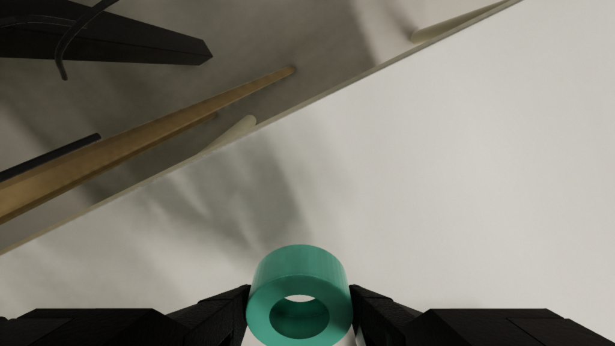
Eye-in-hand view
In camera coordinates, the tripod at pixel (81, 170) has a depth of 22cm.
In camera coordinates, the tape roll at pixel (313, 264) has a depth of 11cm.
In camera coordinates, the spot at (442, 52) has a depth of 12cm.
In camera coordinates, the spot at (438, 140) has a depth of 14cm.
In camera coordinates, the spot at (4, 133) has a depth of 86cm.
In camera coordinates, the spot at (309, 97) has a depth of 83cm.
